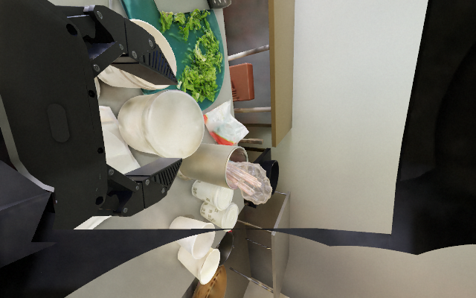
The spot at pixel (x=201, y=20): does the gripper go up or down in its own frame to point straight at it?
Up
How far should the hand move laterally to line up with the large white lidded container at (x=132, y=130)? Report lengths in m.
Left: 0.091 meters
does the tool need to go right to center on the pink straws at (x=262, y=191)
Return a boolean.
True
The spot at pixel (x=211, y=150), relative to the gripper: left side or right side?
Right
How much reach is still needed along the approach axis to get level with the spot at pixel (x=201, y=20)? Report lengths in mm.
252 millimeters
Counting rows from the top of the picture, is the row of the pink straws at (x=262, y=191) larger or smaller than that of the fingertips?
Larger
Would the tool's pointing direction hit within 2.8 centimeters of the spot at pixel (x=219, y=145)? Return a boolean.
False
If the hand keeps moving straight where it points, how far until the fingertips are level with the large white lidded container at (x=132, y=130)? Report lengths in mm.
43 millimeters
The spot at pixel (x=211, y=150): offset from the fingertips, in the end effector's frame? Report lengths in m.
Right: 0.016 meters; down: 0.061 meters; forward: 0.142 meters
